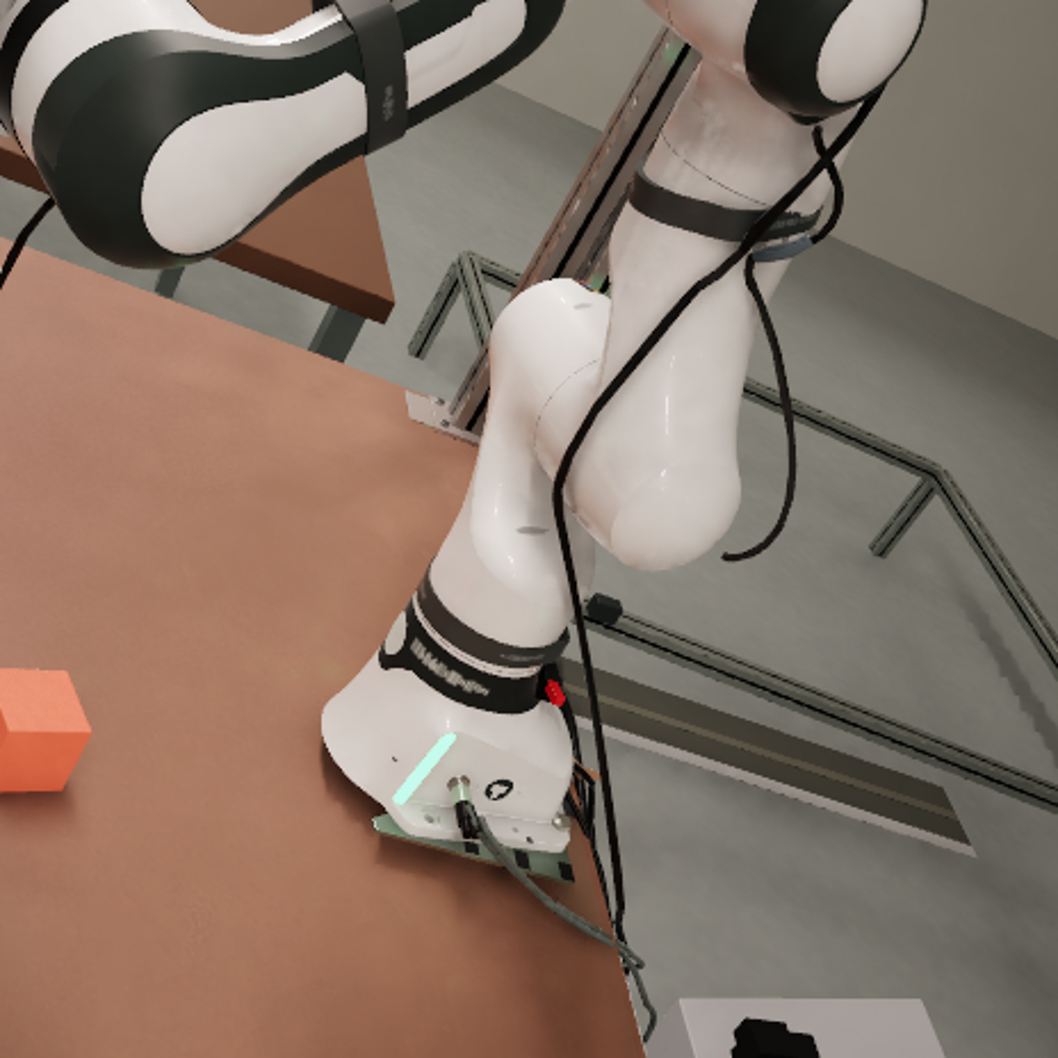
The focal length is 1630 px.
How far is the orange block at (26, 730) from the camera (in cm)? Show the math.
Actual span: about 8.3 cm
Endpoints: (26, 670), (26, 791)
Span in the image = 791 - 670 = 121 px
Distance = focal length * actual span / span in the image = 1630 * 8.3 / 121 = 111.8 cm
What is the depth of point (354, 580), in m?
1.53
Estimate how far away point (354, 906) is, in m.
1.19
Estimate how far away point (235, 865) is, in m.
1.17
